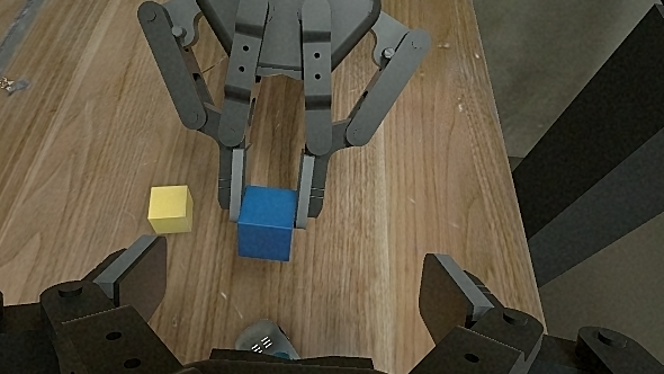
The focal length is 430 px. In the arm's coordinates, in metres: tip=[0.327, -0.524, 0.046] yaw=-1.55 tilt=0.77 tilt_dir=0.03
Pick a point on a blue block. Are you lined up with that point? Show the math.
Blue block: pixel (272, 216)
Going straight down, the gripper lands at: (288, 346)
Offset right in the picture ≈ -0.011 m
Offset up in the picture ≈ 0.034 m
Picture right, in the arm's axes = (cos(yaw), sin(yaw)) = (cos(-1.55), sin(-1.55)) = (0.021, -1.000)
Picture up, in the arm's axes = (-sin(yaw), cos(yaw)) = (1.000, 0.021)
Move = offset right × picture right + offset up × picture up = -0.011 × (0.021, -1.000) + 0.034 × (1.000, 0.021) = (0.034, 0.012) m
New position = tip + move = (0.327, -0.524) + (0.034, 0.012) = (0.361, -0.512) m
Distance to move = √(0.034² + 0.012²) = 0.036 m
Lined up (within 0.02 m)? 0.036 ≥ 0.02, so no
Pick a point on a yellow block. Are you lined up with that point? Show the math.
Yellow block: pixel (163, 216)
Going straight down, the gripper lands at: (288, 346)
Offset right in the picture ≈ -0.093 m
Offset up in the picture ≈ 0.076 m
Picture right, in the arm's axes = (cos(yaw), sin(yaw)) = (cos(-1.55), sin(-1.55)) = (0.021, -1.000)
Picture up, in the arm's axes = (-sin(yaw), cos(yaw)) = (1.000, 0.021)
Move = offset right × picture right + offset up × picture up = -0.093 × (0.021, -1.000) + 0.076 × (1.000, 0.021) = (0.074, 0.095) m
New position = tip + move = (0.327, -0.524) + (0.074, 0.095) = (0.401, -0.429) m
Distance to move = √(0.074² + 0.095²) = 0.120 m
Lined up (within 0.02 m)? 0.120 ≥ 0.02, so no
